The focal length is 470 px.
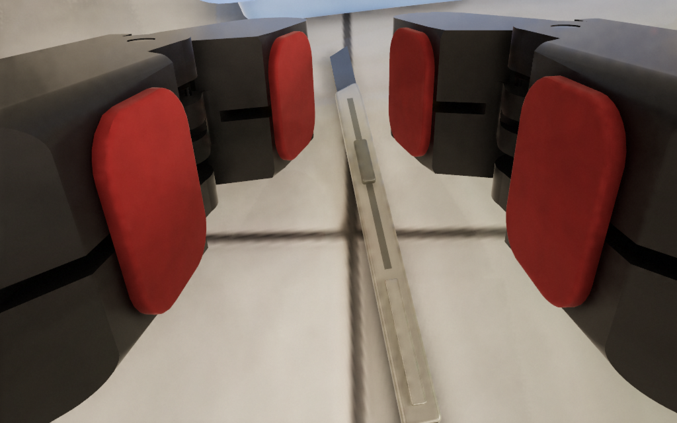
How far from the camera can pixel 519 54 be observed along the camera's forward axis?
100 mm

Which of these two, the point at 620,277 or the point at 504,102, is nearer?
the point at 620,277

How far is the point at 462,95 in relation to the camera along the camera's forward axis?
0.12m

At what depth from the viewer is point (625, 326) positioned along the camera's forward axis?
6.3cm

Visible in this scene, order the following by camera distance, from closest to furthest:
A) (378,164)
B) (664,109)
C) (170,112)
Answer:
(664,109), (170,112), (378,164)

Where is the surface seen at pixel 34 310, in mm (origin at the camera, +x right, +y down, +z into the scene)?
(-38, 12, 58)

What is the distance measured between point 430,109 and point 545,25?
33mm

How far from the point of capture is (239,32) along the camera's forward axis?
122 mm

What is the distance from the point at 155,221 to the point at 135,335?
18mm

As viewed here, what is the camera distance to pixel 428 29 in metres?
0.12

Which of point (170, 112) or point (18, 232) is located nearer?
point (18, 232)

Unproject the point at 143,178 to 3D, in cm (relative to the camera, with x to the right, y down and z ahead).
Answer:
(-2.9, -0.5, 6.9)

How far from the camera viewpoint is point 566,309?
0.250 feet

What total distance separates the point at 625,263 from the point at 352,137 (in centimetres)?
13.0

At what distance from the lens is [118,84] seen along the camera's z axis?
0.223 ft

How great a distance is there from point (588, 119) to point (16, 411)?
0.08 meters

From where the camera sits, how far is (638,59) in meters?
0.07
